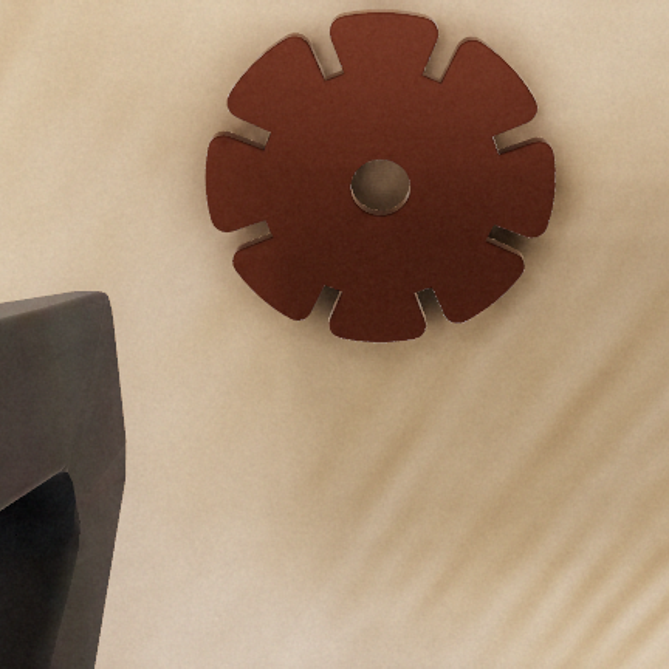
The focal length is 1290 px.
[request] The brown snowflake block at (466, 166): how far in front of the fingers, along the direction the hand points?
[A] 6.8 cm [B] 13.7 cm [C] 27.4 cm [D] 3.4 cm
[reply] D
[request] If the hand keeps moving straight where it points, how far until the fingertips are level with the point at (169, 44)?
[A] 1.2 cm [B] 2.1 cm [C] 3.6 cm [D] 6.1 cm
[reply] C
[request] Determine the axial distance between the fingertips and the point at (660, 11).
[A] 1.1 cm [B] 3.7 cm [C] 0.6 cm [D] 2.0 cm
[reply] B
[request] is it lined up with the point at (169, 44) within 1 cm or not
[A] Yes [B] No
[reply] B
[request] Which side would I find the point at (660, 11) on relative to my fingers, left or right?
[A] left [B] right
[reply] B
